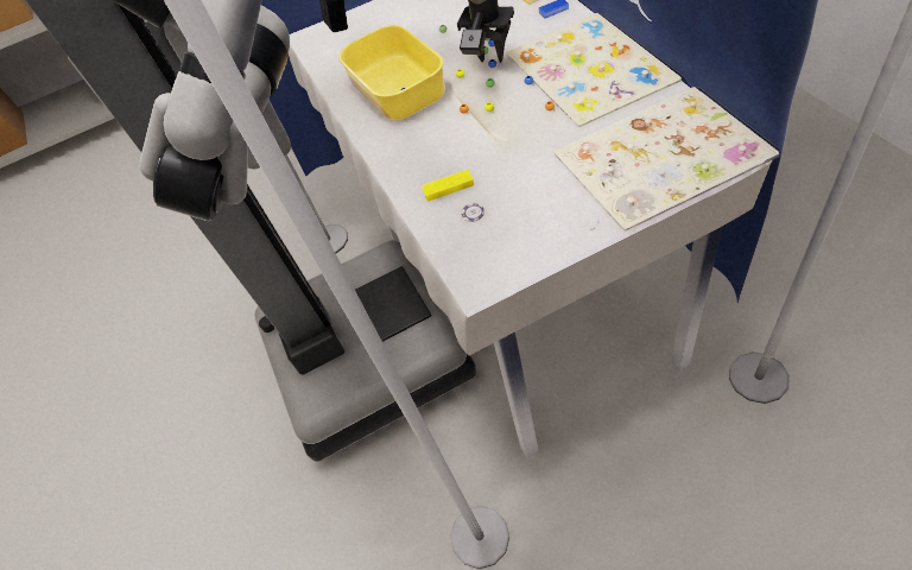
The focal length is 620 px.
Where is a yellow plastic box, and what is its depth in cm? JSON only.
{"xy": [381, 74], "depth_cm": 136.1}
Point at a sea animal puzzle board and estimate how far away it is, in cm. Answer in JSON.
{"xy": [599, 93], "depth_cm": 118.4}
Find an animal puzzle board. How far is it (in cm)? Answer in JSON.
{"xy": [631, 170], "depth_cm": 104.8}
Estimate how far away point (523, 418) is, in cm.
137.5
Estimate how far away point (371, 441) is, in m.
1.657
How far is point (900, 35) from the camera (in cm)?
80.9
